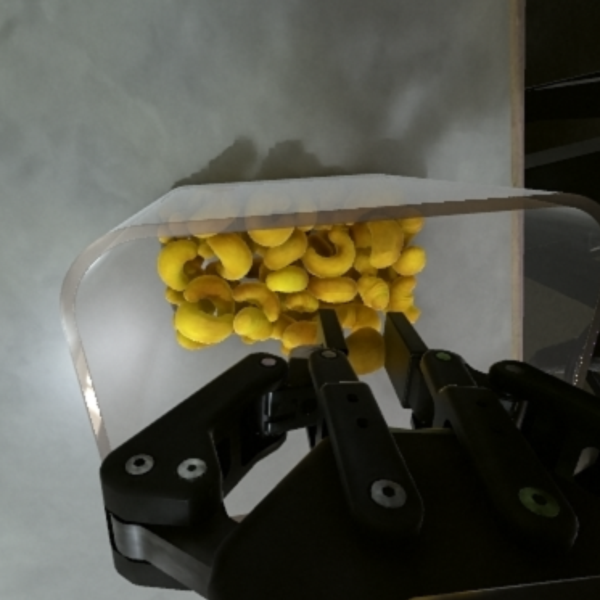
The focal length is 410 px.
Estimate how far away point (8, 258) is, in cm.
23.8
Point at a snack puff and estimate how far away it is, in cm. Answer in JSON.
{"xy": [169, 266], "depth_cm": 21.0}
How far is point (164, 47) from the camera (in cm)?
21.0
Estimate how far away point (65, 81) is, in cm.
21.0
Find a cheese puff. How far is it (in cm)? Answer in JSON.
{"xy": [256, 288], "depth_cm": 22.2}
